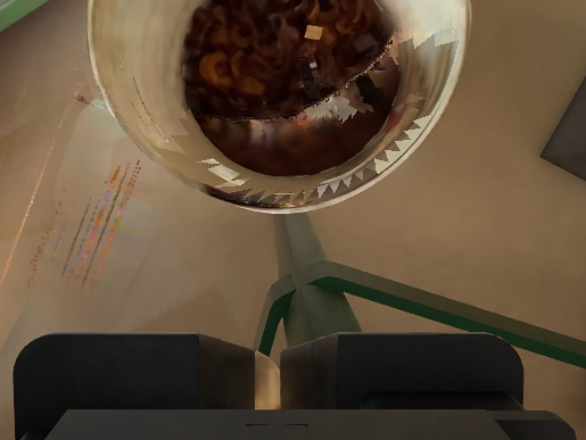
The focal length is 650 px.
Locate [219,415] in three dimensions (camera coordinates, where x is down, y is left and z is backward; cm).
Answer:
(2.2, 0.8, -7.3)

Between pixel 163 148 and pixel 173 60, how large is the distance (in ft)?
0.532

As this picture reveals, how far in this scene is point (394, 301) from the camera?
440 mm

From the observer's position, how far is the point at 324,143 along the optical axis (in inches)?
24.39

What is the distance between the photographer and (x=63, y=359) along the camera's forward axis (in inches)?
3.90

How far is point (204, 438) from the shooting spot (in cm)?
6.7

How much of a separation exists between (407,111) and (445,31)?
8.5 cm

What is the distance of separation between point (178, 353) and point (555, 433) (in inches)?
2.11

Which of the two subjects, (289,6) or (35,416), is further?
(289,6)

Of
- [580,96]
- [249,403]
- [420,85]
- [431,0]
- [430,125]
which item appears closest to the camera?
[249,403]

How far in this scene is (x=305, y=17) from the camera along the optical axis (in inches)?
24.33

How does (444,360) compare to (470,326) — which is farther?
(470,326)

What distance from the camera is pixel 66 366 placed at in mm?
99

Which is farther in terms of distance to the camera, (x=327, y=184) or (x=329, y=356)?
(x=327, y=184)

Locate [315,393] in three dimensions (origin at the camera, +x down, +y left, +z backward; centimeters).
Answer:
(3.1, -0.4, -11.8)

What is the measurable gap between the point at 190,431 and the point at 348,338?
3.8 centimetres

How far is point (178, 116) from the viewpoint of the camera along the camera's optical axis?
56.5cm

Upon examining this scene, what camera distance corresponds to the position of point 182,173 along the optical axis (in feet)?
1.431

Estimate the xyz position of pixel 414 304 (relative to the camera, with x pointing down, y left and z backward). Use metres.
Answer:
(0.056, -0.081, -0.440)

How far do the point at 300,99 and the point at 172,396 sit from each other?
1.768ft

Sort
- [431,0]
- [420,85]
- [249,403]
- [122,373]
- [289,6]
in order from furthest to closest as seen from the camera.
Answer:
[289,6]
[420,85]
[431,0]
[249,403]
[122,373]

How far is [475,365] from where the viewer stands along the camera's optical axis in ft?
0.334
